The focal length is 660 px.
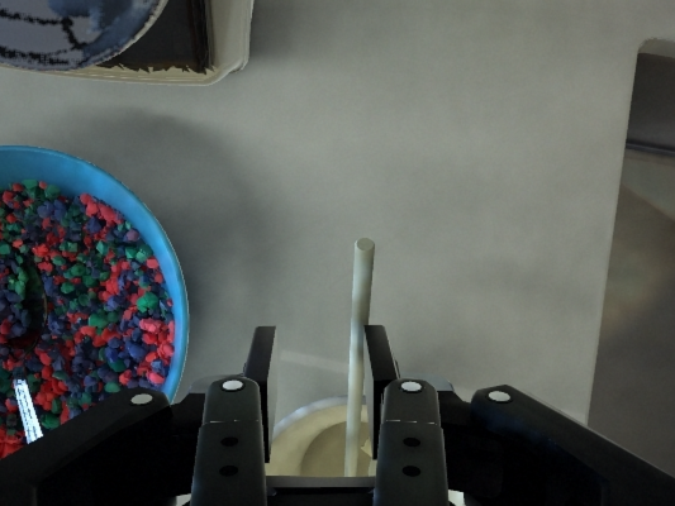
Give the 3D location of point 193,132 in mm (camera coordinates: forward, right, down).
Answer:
(383, -84, -70)

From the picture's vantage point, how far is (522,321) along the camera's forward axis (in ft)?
1.190

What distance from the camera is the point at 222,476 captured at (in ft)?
0.347

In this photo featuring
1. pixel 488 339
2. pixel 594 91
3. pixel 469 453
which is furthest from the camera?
pixel 594 91

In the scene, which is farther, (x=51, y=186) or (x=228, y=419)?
(x=51, y=186)

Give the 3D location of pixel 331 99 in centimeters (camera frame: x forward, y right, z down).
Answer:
(38.6, -0.4, -9.0)

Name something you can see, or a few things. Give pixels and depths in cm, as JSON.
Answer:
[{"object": "thin beige rod", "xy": [351, 449], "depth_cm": 25.9}, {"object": "spoon", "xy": [33, 305], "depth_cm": 33.4}]

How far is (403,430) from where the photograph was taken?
4.73 inches

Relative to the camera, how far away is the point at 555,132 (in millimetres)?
381

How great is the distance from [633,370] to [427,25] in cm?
31.2

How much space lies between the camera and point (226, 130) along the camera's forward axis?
383 mm

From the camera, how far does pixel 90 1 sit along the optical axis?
256mm

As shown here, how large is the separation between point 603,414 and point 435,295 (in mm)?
231

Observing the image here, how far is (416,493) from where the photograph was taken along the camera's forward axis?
4.02 inches

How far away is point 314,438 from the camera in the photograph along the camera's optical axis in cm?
34.4

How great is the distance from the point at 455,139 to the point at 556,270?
93 millimetres

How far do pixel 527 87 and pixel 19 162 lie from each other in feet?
0.914

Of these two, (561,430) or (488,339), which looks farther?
(488,339)
